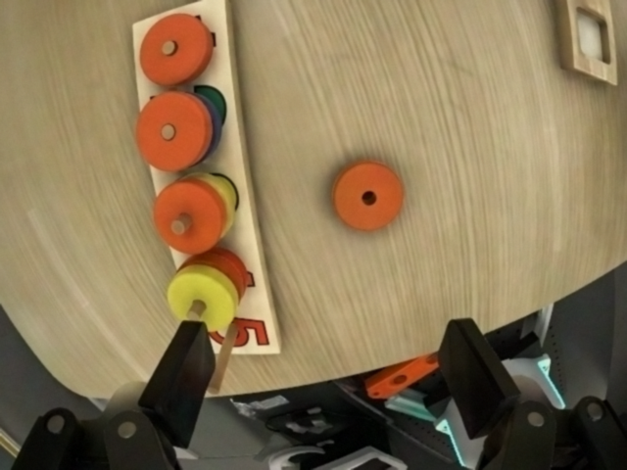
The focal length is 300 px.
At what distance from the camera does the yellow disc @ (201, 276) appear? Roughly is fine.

~13 cm

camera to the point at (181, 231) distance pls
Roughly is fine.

~12 cm

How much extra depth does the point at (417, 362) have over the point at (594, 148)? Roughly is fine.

~17 cm

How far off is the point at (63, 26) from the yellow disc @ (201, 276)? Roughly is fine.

~20 cm

